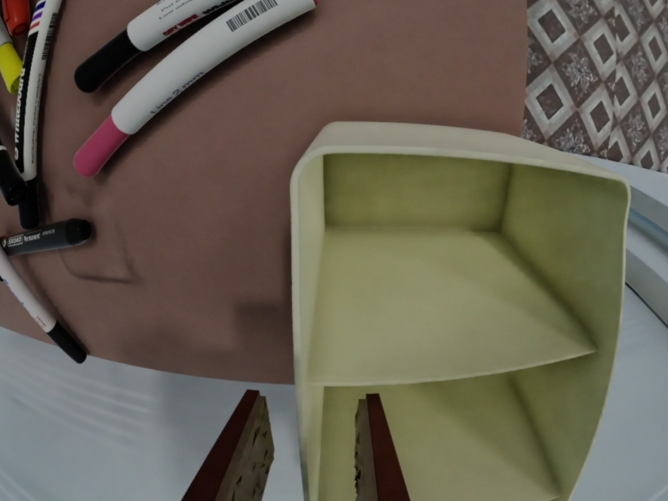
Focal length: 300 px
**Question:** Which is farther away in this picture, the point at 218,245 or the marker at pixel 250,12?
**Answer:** The point at 218,245.

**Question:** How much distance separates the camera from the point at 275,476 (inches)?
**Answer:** Approximately 6.7 inches.

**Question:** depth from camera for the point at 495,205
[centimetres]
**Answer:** Approximately 12.4 centimetres.

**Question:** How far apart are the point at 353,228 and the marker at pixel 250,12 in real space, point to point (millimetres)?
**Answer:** Approximately 97 millimetres.

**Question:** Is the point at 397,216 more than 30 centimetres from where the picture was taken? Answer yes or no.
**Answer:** No.

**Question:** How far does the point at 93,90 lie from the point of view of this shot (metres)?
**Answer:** Approximately 0.092 metres.

